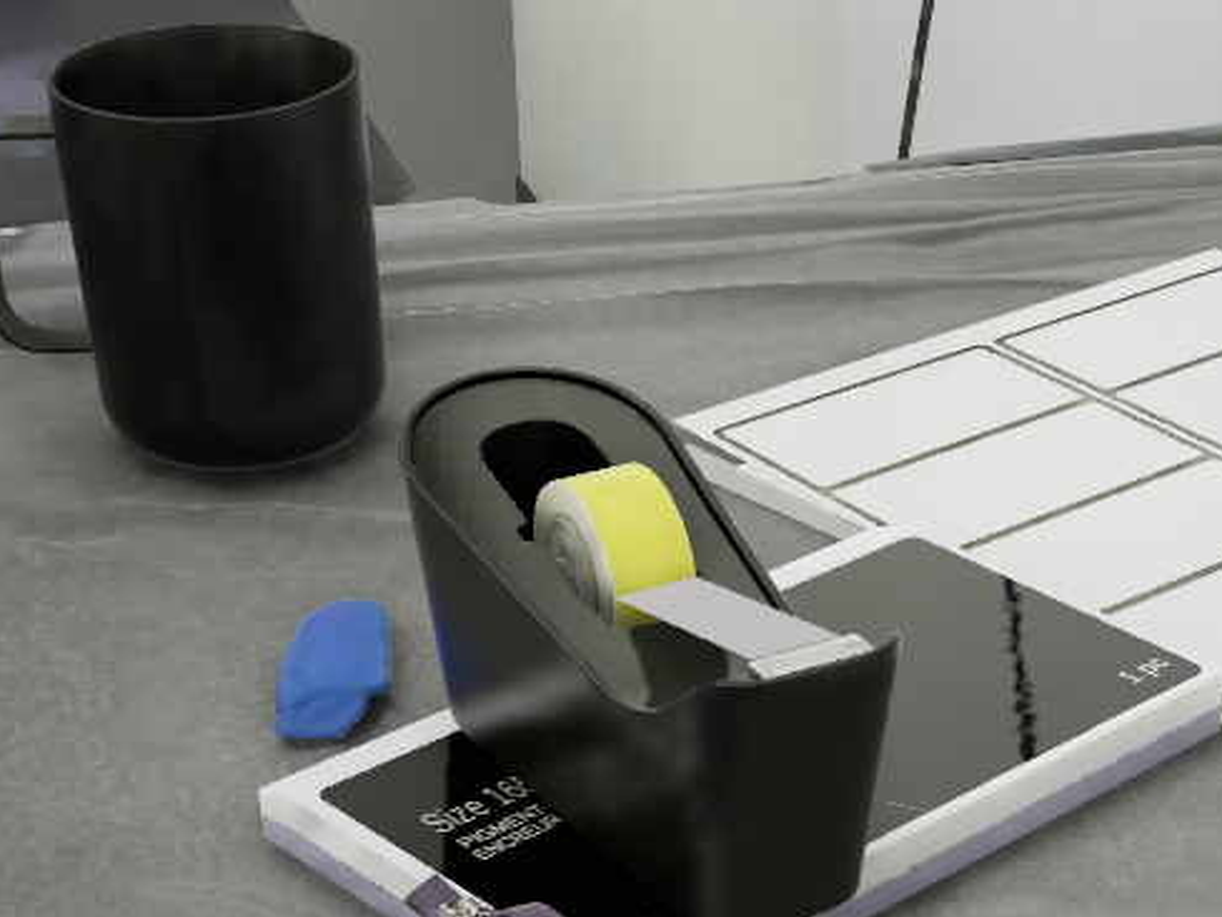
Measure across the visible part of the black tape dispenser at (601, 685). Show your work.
Actual span ≈ 7.3 cm
Opposite edges: (516, 779), (741, 534)
Span in pixels = √((741 − 516)² + (779 − 534)²) = 333 px
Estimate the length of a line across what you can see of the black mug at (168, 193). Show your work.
Actual span ≈ 12.5 cm
Opposite edges: (155, 27), (191, 468)
Span in pixels = √((191 − 155)² + (468 − 27)²) = 442 px
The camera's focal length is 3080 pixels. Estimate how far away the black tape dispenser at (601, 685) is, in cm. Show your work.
Depth = focal length × actual span ÷ span in pixels = 3080 × 7.3 ÷ 333 = 67.5 cm
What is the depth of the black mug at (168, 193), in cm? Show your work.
Depth = focal length × actual span ÷ span in pixels = 3080 × 12.5 ÷ 442 = 87.1 cm
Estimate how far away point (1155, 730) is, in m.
0.720
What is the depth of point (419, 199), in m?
1.038
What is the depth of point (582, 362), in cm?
92.5
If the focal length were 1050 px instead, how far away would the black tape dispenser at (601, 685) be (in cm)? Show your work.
Depth = focal length × actual span ÷ span in pixels = 1050 × 7.3 ÷ 333 = 23.0 cm
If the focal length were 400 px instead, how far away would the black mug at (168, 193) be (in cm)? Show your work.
Depth = focal length × actual span ÷ span in pixels = 400 × 12.5 ÷ 442 = 11.3 cm
